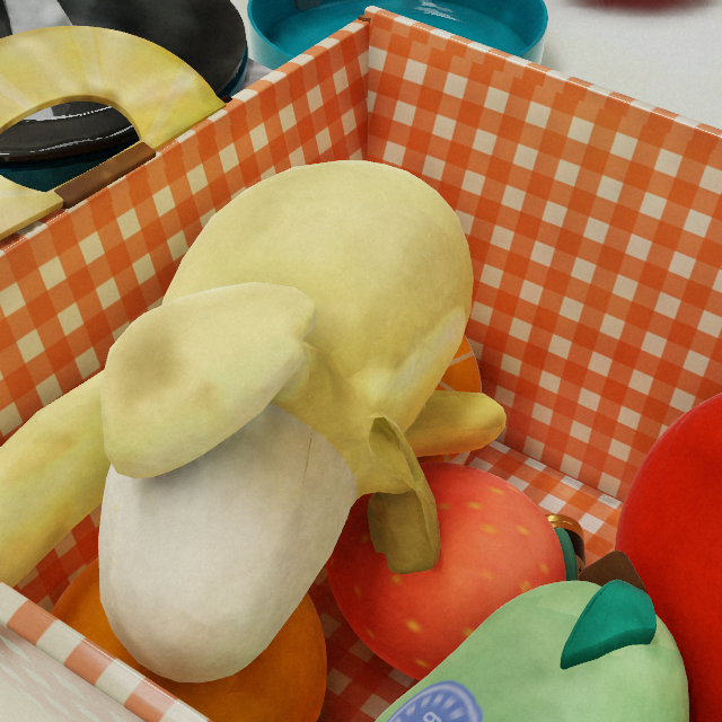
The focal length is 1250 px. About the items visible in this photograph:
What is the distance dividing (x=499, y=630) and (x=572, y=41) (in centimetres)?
35.4

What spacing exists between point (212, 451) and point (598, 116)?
128 millimetres

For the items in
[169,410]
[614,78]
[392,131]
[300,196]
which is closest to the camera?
[169,410]

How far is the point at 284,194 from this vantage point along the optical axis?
238 millimetres

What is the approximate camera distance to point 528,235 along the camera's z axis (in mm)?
300

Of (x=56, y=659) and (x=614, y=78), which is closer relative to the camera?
(x=56, y=659)

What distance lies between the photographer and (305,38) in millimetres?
504

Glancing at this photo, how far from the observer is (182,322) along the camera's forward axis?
0.19 meters

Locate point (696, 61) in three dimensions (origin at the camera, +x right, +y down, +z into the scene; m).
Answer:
(0.134, -0.120, 0.501)

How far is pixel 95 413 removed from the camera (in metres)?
0.23

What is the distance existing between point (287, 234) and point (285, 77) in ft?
0.23

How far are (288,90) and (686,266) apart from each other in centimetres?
9.9

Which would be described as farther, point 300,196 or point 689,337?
point 689,337

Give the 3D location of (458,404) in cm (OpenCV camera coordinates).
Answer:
(2.1, 0.9, 26.3)

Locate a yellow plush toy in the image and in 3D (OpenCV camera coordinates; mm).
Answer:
[237, 359], at (-19, 0, 191)

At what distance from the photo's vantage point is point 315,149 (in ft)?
0.99

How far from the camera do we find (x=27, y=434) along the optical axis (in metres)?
0.22

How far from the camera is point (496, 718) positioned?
0.649 ft
